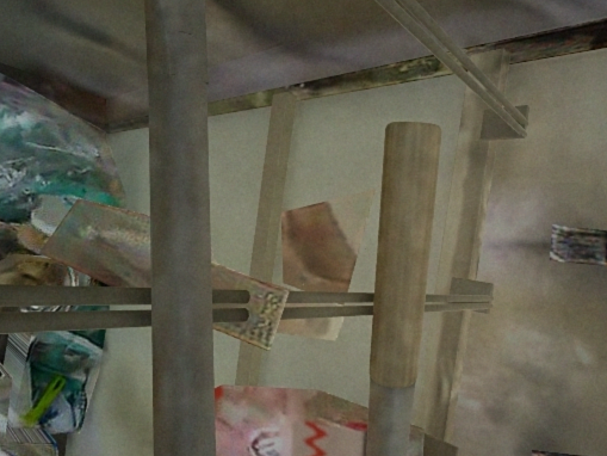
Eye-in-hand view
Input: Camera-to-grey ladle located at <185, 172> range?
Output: ~10.4 cm
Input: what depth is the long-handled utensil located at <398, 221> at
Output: ~16.9 cm
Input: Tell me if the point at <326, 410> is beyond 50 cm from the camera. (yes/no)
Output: no
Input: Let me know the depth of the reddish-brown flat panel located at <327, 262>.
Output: ~25.4 cm
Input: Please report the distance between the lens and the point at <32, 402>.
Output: ~84.0 cm
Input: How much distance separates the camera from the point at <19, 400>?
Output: ~82.6 cm
